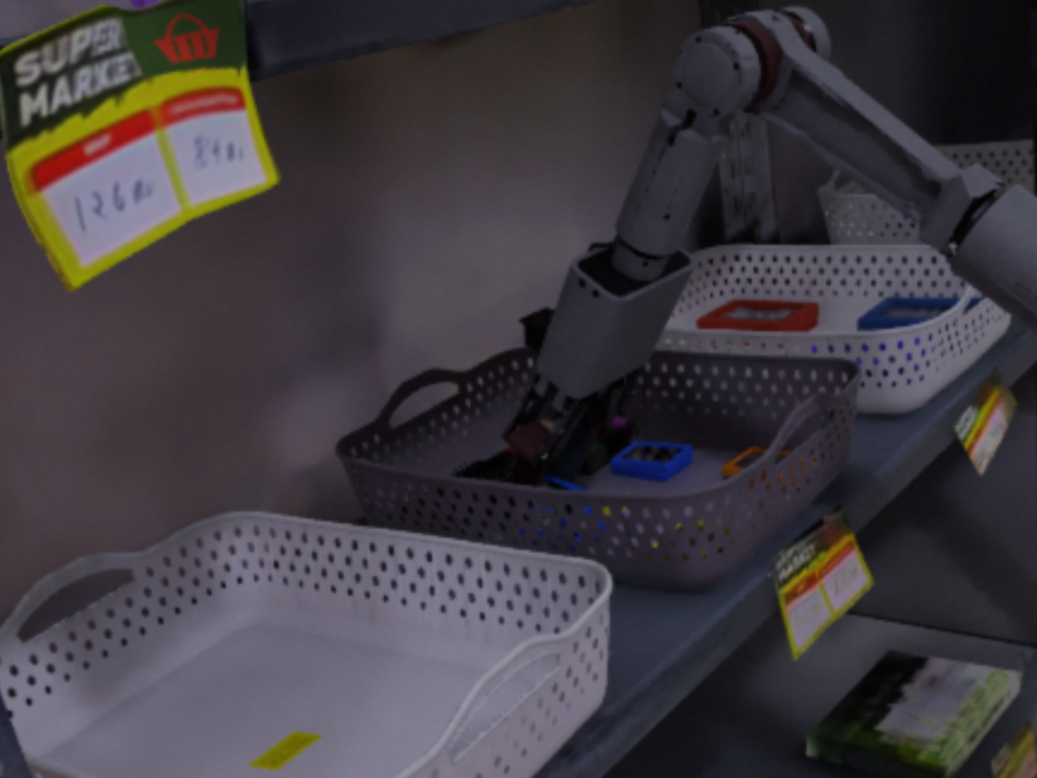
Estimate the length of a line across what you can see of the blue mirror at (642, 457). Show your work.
Physical size ≈ 5.9 cm
Endpoints: (614, 457), (688, 457)
Apparent size = 688 − 614 = 74 px
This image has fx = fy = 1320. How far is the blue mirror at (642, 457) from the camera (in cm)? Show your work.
Distance from the camera = focal length × physical size ÷ apparent size = 1320 × 5.9 ÷ 74 = 105.2 cm
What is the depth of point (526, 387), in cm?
114.1
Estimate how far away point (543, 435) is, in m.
0.863
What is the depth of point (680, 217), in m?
0.751
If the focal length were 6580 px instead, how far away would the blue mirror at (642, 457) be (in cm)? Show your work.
Distance from the camera = focal length × physical size ÷ apparent size = 6580 × 5.9 ÷ 74 = 524.6 cm
